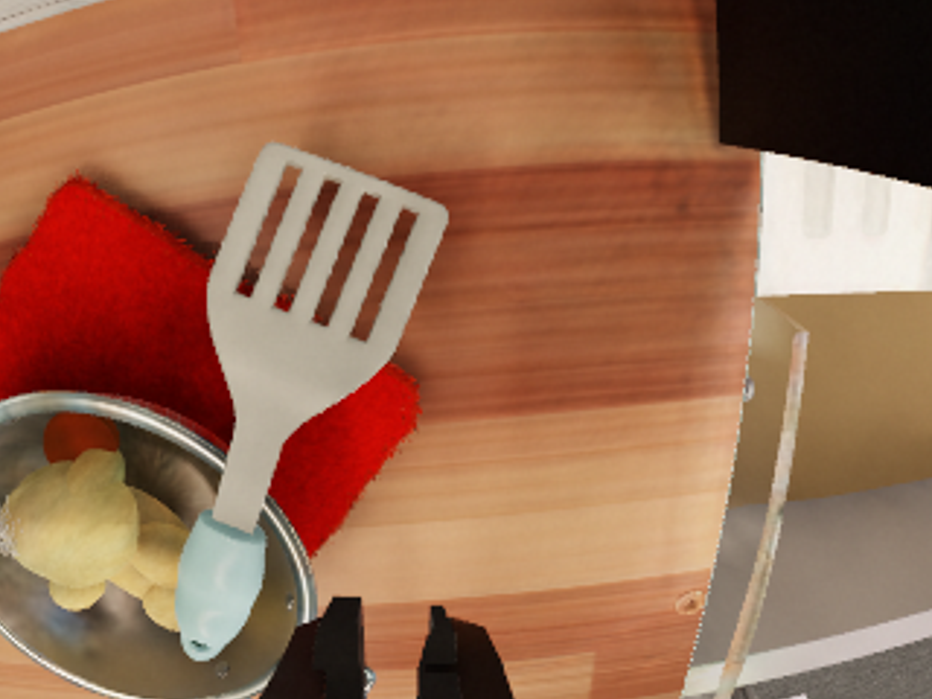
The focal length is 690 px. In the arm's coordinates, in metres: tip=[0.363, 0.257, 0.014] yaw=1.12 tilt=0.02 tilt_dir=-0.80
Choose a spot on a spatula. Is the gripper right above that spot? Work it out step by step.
Spatula: pixel (286, 353)
Going straight down, the gripper lands at: (398, 463)
Offset right in the image ≈ -0.019 m
Offset up in the image ≈ 0.048 m
Image right, in the arm's axes = (cos(yaw), sin(yaw)) = (cos(1.12), sin(1.12)) = (0.436, 0.900)
Image up, in the arm's axes = (-sin(yaw), cos(yaw)) = (-0.900, 0.436)
Move = offset right · image right + offset up · image up = -0.019 · (0.436, 0.900) + 0.048 · (-0.900, 0.436) = (-0.051, 0.004) m
Goal = tip + move = (0.363, 0.257) + (-0.051, 0.004) = (0.312, 0.261) m
Length of the move = √((-0.051)² + 0.004²) = 0.051 m
Lined up (within 0.02 m)? 0.051 ≥ 0.02, so no
